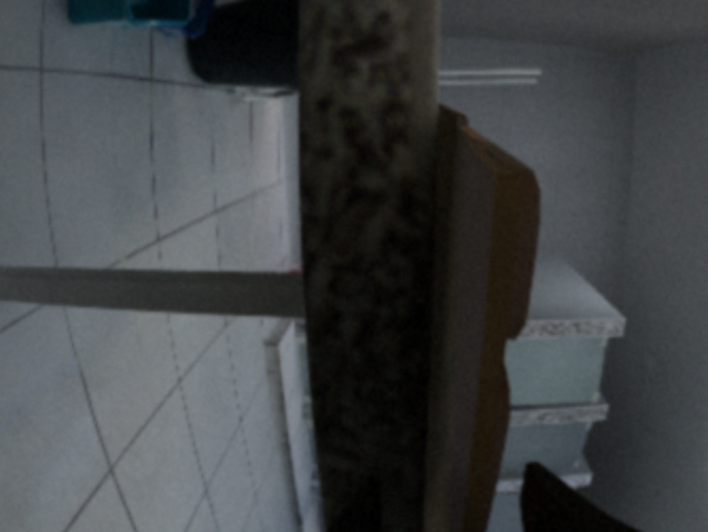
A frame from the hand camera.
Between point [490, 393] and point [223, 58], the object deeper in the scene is point [223, 58].
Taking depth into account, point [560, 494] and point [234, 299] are 0.3 metres apart.
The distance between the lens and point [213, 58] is 1.4 metres.
